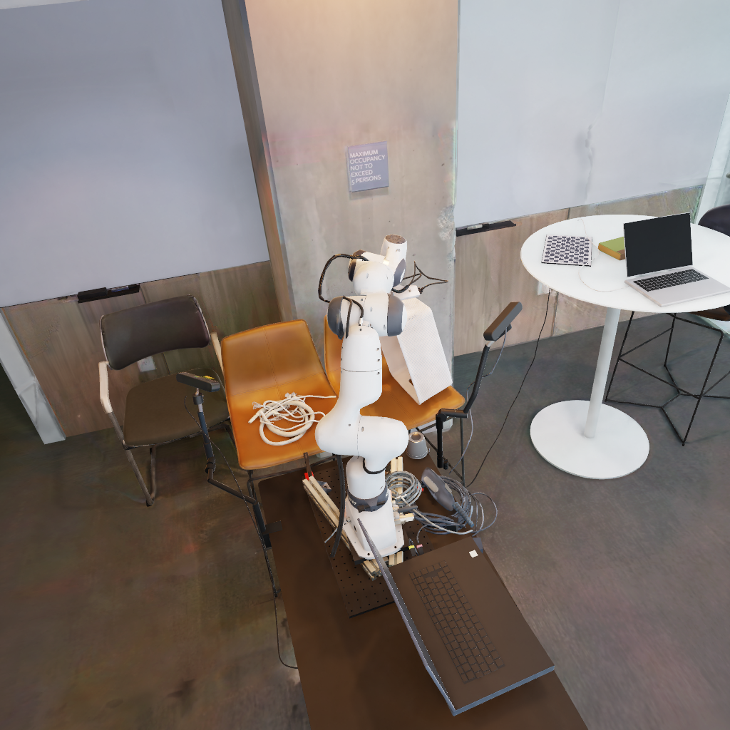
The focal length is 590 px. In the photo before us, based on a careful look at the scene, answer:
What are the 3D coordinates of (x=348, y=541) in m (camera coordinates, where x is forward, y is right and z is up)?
(1.744, -0.050, -0.522)

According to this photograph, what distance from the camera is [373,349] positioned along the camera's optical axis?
1514mm

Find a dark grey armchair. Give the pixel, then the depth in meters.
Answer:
(162, 400), 2.909 meters

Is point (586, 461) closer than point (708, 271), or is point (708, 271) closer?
point (708, 271)

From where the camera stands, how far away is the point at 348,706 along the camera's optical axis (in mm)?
1418

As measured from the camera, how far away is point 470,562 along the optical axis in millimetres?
1587

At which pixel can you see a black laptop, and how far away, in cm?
[502,649], 139.0 cm

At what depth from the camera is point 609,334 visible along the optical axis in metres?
2.713

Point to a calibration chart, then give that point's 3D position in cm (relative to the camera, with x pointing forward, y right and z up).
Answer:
(580, 249), at (260.4, 95.2, 51.1)

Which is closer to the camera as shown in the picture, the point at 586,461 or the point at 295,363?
the point at 295,363

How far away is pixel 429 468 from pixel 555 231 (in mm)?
1451

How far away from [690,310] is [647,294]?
0.524 ft

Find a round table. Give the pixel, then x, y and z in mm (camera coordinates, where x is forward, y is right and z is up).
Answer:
(614, 454), at (2985, 1261, -453)

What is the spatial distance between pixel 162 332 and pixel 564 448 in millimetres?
2128

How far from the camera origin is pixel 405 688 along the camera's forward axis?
144.1 centimetres

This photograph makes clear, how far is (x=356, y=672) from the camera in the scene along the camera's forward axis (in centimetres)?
148.2

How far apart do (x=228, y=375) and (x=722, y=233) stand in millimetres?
2256

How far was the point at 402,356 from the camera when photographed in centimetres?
251.4

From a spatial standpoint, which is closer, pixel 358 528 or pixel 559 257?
pixel 358 528

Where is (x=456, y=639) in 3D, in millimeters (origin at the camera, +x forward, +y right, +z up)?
(1418, 220, -659)

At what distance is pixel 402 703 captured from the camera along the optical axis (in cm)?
141.3
